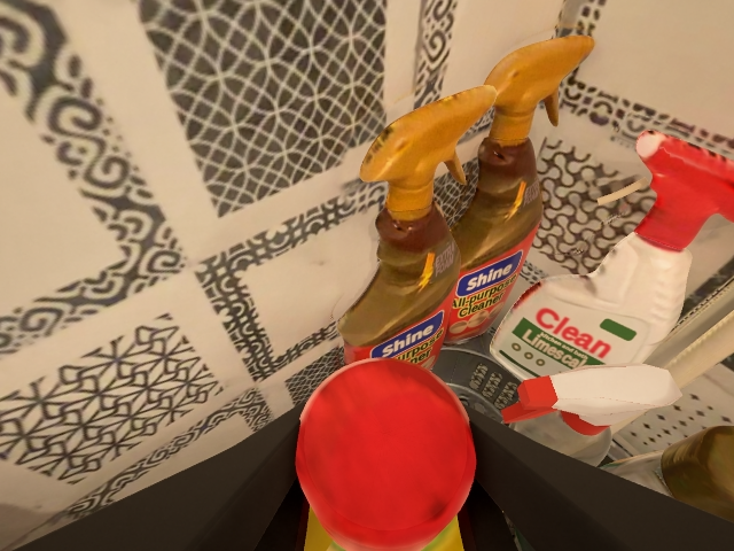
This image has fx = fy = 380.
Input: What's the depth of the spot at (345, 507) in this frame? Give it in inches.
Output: 2.4
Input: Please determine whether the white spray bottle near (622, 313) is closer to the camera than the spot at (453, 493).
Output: No.
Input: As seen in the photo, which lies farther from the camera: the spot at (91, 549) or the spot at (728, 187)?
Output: spot at (728, 187)
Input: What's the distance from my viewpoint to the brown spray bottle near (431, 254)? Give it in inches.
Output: 9.2
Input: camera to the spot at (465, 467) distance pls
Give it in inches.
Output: 2.6
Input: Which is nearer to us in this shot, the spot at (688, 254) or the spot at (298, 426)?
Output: spot at (298, 426)
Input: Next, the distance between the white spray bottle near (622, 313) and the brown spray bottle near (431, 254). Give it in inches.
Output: 5.8
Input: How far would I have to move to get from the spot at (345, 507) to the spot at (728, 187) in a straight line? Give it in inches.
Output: 10.1
